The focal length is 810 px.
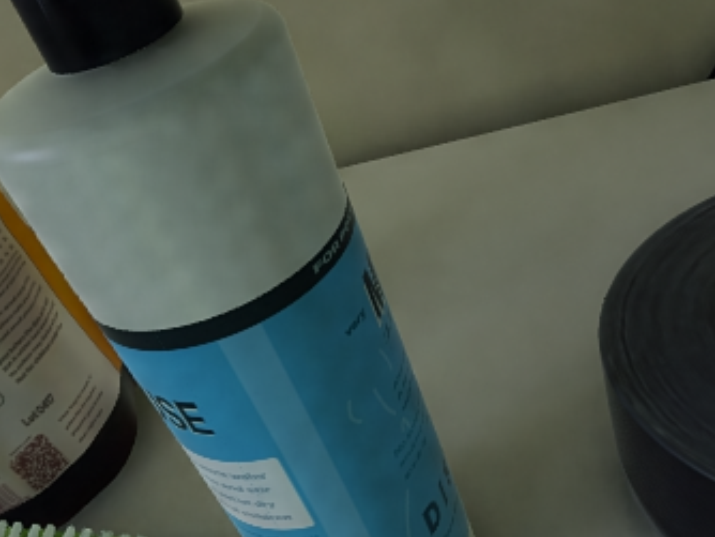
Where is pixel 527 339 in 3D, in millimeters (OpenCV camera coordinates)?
(69, 30, 326)

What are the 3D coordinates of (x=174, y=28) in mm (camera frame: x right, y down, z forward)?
(-33, -43, 152)

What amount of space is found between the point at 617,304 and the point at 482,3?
267mm

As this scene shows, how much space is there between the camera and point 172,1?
5.93 inches

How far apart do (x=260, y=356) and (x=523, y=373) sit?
17.3 centimetres

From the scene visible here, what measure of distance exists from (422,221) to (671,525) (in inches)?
9.12

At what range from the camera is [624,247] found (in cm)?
35.5

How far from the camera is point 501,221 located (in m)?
0.402

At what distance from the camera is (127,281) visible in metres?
0.150

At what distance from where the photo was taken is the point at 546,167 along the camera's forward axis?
1.409 ft

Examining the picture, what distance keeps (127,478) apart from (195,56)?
0.236m

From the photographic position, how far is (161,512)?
0.309m

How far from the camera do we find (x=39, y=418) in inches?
12.27

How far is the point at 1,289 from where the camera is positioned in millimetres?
312
